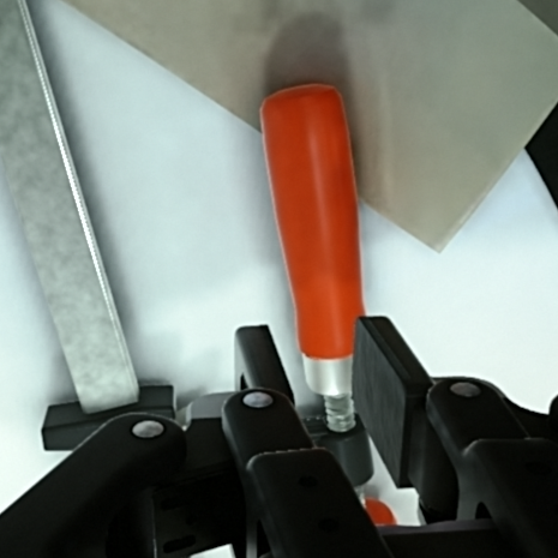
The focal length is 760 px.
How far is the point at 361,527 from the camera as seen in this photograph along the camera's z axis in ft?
0.287

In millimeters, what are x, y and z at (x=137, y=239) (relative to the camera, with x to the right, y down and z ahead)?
(-44, -12, 233)

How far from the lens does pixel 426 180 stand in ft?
0.789

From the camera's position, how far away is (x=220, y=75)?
0.725ft

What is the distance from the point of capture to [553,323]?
26.6 centimetres

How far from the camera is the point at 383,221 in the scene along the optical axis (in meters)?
0.245

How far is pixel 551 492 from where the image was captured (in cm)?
9.5

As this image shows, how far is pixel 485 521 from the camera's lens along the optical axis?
0.334 ft

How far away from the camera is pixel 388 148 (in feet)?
0.772

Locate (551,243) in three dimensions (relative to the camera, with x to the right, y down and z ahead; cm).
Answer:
(8.7, -1.1, 25.6)

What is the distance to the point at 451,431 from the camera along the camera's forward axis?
11.8 cm

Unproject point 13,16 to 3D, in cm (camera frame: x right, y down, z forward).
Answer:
(-7.0, -6.9, 19.7)
